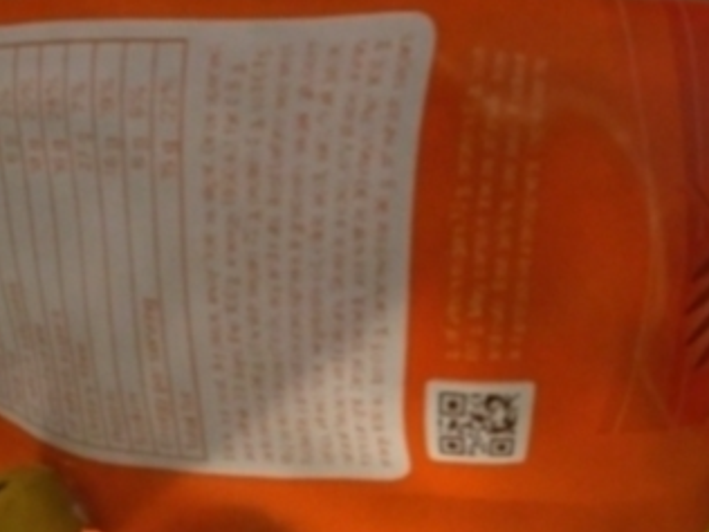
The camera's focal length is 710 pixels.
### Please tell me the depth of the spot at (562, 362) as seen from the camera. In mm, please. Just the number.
73

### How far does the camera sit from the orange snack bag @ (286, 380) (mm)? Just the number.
77

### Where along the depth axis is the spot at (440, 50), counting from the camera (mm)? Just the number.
64

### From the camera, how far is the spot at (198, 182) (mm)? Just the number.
70

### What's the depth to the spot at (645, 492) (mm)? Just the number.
82

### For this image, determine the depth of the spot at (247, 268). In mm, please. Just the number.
72

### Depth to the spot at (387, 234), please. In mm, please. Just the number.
69

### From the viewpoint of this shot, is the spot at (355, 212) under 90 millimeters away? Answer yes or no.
Yes

